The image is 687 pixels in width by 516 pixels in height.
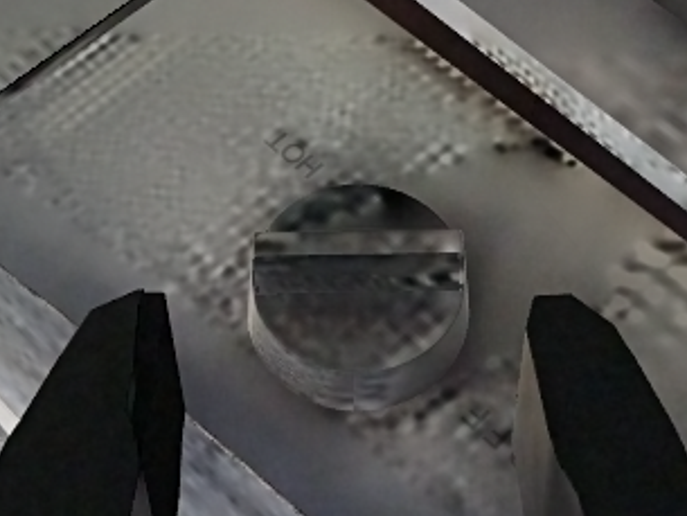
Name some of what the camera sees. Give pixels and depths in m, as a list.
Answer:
- gray stove knob (350,312): 0.188 m

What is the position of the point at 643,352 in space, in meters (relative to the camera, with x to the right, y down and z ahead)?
(0.055, 0.017, 0.198)

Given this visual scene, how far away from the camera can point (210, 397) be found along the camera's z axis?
0.195m

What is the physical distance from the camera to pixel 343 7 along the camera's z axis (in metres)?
0.239

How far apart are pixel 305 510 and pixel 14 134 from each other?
99 mm

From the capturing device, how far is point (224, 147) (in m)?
0.222

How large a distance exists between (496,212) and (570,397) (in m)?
0.085

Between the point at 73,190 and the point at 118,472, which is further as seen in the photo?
the point at 73,190

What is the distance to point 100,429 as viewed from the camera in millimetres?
126

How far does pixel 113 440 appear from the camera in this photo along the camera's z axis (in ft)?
0.408

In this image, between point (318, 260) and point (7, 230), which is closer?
point (318, 260)

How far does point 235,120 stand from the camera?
0.225 m

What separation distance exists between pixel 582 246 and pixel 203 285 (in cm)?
7.3

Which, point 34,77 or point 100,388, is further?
point 34,77

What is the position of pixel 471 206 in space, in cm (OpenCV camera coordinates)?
(2.5, -1.0, 21.4)

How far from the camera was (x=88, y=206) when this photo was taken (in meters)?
0.215

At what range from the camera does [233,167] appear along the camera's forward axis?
8.63 inches

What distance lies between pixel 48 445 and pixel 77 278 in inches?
3.38
